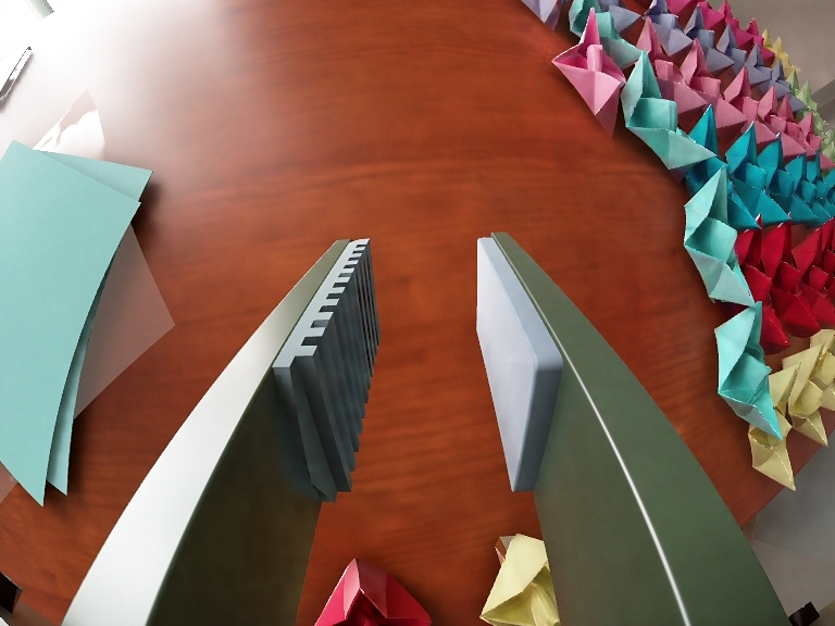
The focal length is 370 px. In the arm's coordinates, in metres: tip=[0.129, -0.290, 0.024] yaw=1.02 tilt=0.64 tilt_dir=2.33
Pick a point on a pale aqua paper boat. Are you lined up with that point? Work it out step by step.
Pale aqua paper boat: pixel (702, 241)
Spot straight below the gripper: (401, 319)
Offset right in the image ~ 0.156 m
Offset up in the image ~ 0.036 m
Image right, in the arm's axes = (cos(yaw), sin(yaw)) = (cos(1.02), sin(1.02)) = (0.523, 0.852)
Image up, in the arm's axes = (-sin(yaw), cos(yaw)) = (-0.852, 0.523)
Move = offset right * image right + offset up * image up = 0.156 * (0.523, 0.852) + 0.036 * (-0.852, 0.523) = (0.051, 0.152) m
Target = tip + move = (0.129, -0.290) + (0.051, 0.152) = (0.180, -0.138) m
Distance to move = sqrt(0.051**2 + 0.152**2) = 0.160 m
Lined up (within 0.02 m)? 0.160 >= 0.02, so no
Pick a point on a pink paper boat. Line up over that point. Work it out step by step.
Pink paper boat: pixel (596, 91)
Spot straight below the gripper: (401, 319)
Offset right in the image ~ 0.101 m
Offset up in the image ~ 0.115 m
Image right, in the arm's axes = (cos(yaw), sin(yaw)) = (cos(1.02), sin(1.02)) = (0.523, 0.852)
Image up, in the arm's axes = (-sin(yaw), cos(yaw)) = (-0.852, 0.523)
Move = offset right * image right + offset up * image up = 0.101 * (0.523, 0.852) + 0.115 * (-0.852, 0.523) = (-0.045, 0.146) m
Target = tip + move = (0.129, -0.290) + (-0.045, 0.146) = (0.084, -0.144) m
Distance to move = sqrt((-0.045)**2 + 0.146**2) = 0.153 m
Lined up before moving (within 0.02 m)? 0.153 >= 0.02, so no
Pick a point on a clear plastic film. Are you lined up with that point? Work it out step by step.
Clear plastic film: pixel (131, 315)
Spot straight below the gripper: (401, 319)
Offset right in the image ~ -0.109 m
Offset up in the image ~ 0.002 m
Image right, in the arm's axes = (cos(yaw), sin(yaw)) = (cos(1.02), sin(1.02)) = (0.523, 0.852)
Image up, in the arm's axes = (-sin(yaw), cos(yaw)) = (-0.852, 0.523)
Move = offset right * image right + offset up * image up = -0.109 * (0.523, 0.852) + 0.002 * (-0.852, 0.523) = (-0.059, -0.092) m
Target = tip + move = (0.129, -0.290) + (-0.059, -0.092) = (0.070, -0.382) m
Distance to move = sqrt((-0.059)**2 + (-0.092)**2) = 0.109 m
Lined up (within 0.02 m)? 0.109 >= 0.02, so no
